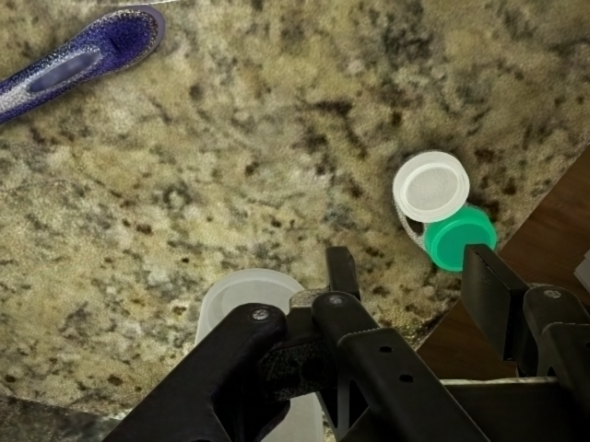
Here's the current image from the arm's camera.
**Question:** how far away is the dark blue razor at 121,49 from the camera in this shot
**Answer:** About 176 mm.

**Question:** what depth is point 517,148 at
**Answer:** About 218 mm.

**Question:** If I'm looking through this camera, how far away is point 229,177?
**Answer:** About 219 mm.

**Question:** Depth of point 29,368 from the viewer?
**Answer:** About 278 mm.

**Question:** Point 484,2 or point 313,365, which one's closer?
**Answer:** Point 313,365.

**Question:** What is the depth value of point 342,31?
**Answer:** About 187 mm.

